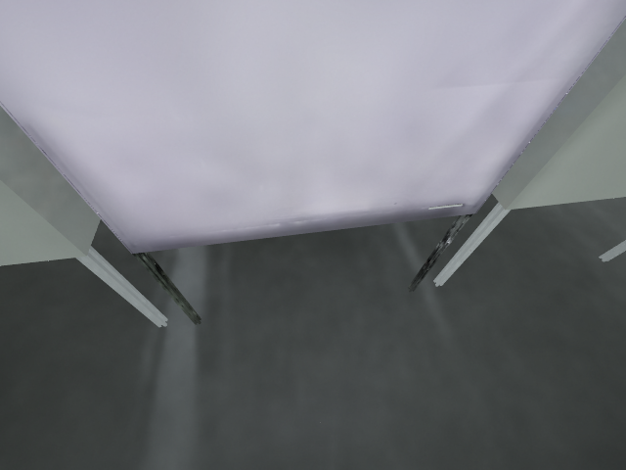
Which one's nearer, the surface at (41, 52) or the surface at (73, 171)? Answer in a sentence. Answer: Between the surface at (41, 52) and the surface at (73, 171), the one closer to the camera is the surface at (41, 52).
Let me know the depth of the surface at (168, 291). A rough figure will do. Answer in a sentence. Answer: The estimated depth of the surface at (168, 291) from the camera is 45 inches.
Compare the depth of the surface at (65, 135) and the surface at (201, 215). Which is farther? Answer in a sentence. Answer: Out of the surface at (65, 135) and the surface at (201, 215), the one further from the camera is the surface at (201, 215).
distance from camera to the surface at (328, 90)? A rough figure will do. Answer in a sentence. Answer: The z-distance from the camera to the surface at (328, 90) is 23 inches.
If I'm looking through this camera, how far away is the surface at (105, 73)? A rough figure will do. Answer in a sentence. Answer: Relative to the camera, the surface at (105, 73) sits at a depth of 19 inches.
